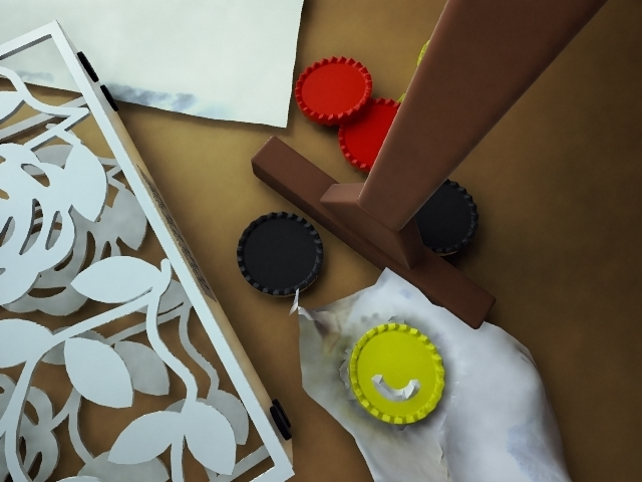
(1) How far off is pixel <382, 178> from the yellow disc near <405, 354>? In centimetres, please. Roughly is fine.
Solution: That's roughly 7 cm.
(2) Find the depth of the red disc near <328, 100>. In centimetres, please. Roughly is fine.
Solution: It's about 17 cm away.
(3) From where this photo was taken, how far away is pixel <309, 334>? In centimetres, please. Roughly is fine.
Solution: I'd estimate 12 cm.
(4) Can you tell how far the yellow disc near <405, 354> is from the camera? In centimetres, please. Roughly is fine.
Solution: It's 14 cm away.
(5) Guess how far the black disc near <290, 243> is from the lens. In centimetres, please. Roughly is fine.
Solution: Approximately 15 cm.
(6) How far away does pixel <194, 300> sit from the point where this was shot? In centimetres, please. Roughly is fine.
Solution: 11 cm or so.
